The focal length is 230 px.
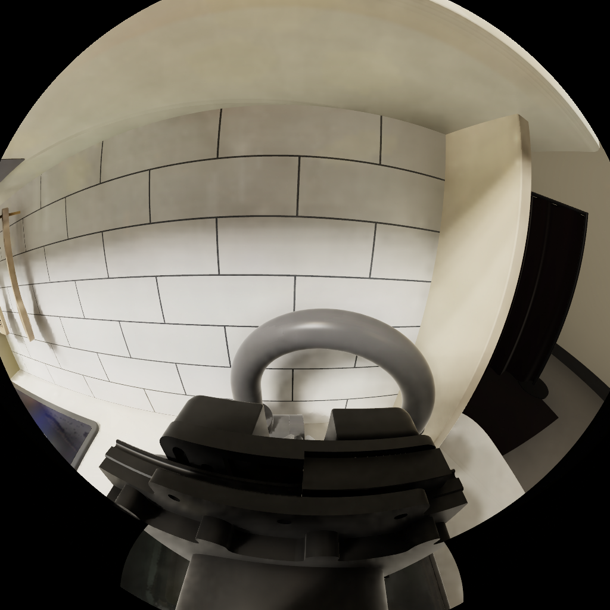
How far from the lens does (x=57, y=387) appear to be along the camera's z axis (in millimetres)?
174

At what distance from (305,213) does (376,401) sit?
17.4 cm

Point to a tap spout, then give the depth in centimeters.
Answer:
[416, 380], 9.9 centimeters

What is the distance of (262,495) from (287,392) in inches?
6.42

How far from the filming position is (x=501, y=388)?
35.31 inches

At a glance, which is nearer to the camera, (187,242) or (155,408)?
(187,242)

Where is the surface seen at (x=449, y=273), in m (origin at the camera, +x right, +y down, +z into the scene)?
(0.094, -0.021, 0.130)

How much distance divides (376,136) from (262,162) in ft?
0.23

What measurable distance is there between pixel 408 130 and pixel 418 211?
56 mm

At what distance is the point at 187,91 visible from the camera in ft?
0.23

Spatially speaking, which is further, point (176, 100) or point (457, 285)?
point (457, 285)

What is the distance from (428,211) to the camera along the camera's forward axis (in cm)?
13.1

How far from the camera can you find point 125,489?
2.7 centimetres

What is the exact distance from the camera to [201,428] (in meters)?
0.04

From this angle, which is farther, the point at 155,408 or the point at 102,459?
the point at 155,408

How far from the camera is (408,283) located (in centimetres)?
15.2

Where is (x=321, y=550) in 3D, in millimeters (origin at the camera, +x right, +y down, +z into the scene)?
(3, 41, 23)

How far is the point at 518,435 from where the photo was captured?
1.968ft
